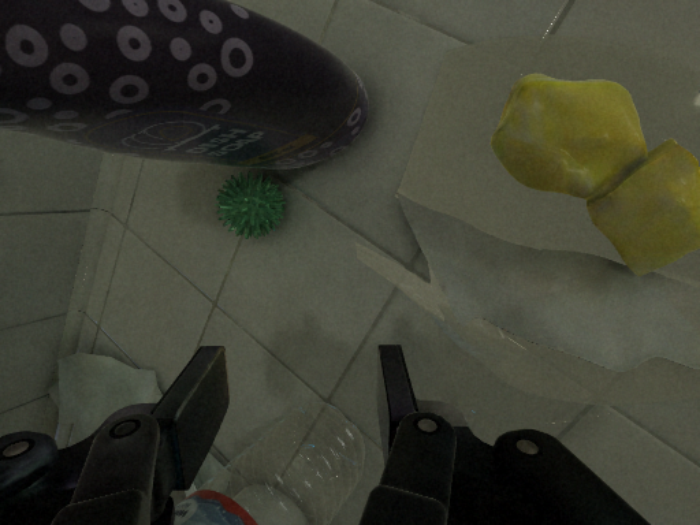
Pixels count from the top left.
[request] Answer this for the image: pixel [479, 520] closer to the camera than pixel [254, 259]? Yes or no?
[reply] yes
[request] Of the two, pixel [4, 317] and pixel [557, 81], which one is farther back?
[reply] pixel [4, 317]
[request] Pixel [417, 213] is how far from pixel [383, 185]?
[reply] 2.7 cm
